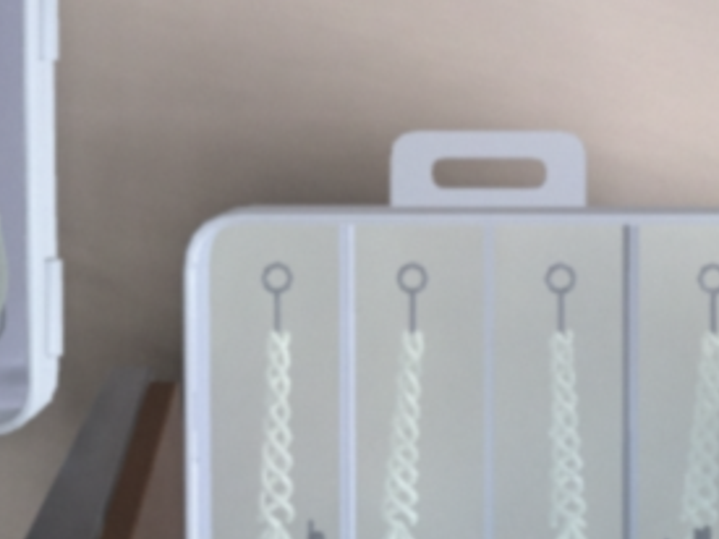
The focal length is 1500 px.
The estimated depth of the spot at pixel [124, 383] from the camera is sixteen centimetres.
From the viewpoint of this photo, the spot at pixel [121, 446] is fifteen centimetres away.
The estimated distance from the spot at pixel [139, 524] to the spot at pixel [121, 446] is one centimetre.
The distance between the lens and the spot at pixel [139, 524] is fifteen centimetres.
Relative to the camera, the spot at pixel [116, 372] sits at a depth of sixteen centimetres.
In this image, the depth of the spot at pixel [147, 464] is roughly fifteen centimetres.
